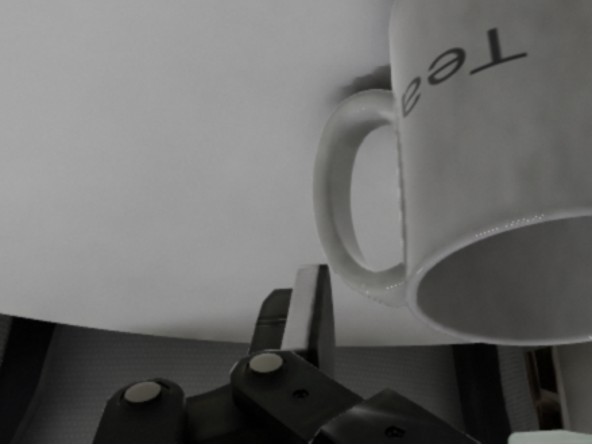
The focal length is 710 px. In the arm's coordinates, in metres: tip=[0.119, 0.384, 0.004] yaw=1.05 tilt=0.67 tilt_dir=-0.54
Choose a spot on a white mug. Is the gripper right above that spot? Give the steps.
White mug: pixel (518, 77)
Where the gripper would land: (475, 3)
Offset right in the picture ≈ 0.003 m
Offset up in the picture ≈ 0.026 m (measured in the arm's xy plane; from this camera angle, the point appears below the landing spot)
Picture right, in the arm's axes = (cos(yaw), sin(yaw)) = (cos(1.05), sin(1.05)) = (0.498, 0.867)
Picture up, in the arm's axes = (-sin(yaw), cos(yaw)) = (-0.867, 0.498)
Move = offset right × picture right + offset up × picture up = 0.003 × (0.498, 0.867) + 0.026 × (-0.867, 0.498) = (-0.021, 0.016) m
New position = tip + move = (0.119, 0.384) + (-0.021, 0.016) = (0.098, 0.400) m
Distance to move = √((-0.021)² + 0.016²) = 0.026 m
Lined up (within 0.02 m)? 0.026 ≥ 0.02, so no
